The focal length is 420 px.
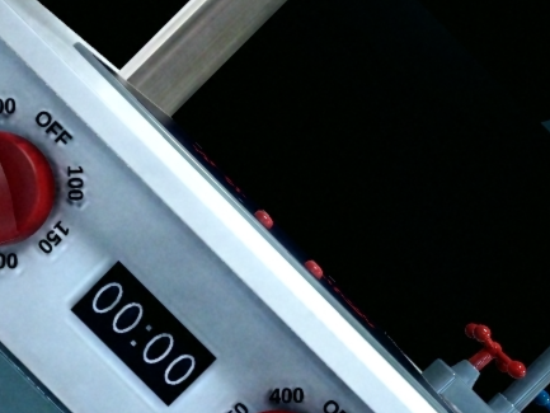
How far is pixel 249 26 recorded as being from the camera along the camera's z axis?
1.203 feet

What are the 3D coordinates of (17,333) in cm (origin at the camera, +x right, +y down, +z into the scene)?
(-9.0, 4.4, 14.5)

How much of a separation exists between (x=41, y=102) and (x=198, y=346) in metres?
0.100

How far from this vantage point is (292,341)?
0.479ft

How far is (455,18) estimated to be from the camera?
0.373 metres

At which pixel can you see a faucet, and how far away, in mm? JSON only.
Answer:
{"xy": [544, 369], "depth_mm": 344}

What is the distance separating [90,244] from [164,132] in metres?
0.065

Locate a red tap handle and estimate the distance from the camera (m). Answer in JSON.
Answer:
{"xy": [478, 362], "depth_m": 0.345}

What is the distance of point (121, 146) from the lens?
5.00 inches

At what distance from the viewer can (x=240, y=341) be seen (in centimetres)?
14.6

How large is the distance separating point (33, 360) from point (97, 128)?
0.276 feet

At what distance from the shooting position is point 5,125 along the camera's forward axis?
0.143m

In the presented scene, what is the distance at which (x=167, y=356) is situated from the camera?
0.145 meters

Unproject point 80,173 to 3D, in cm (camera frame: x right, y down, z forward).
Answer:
(-6.7, -1.1, 14.4)

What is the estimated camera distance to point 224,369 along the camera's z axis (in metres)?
0.146

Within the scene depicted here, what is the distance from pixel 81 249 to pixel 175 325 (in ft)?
0.137
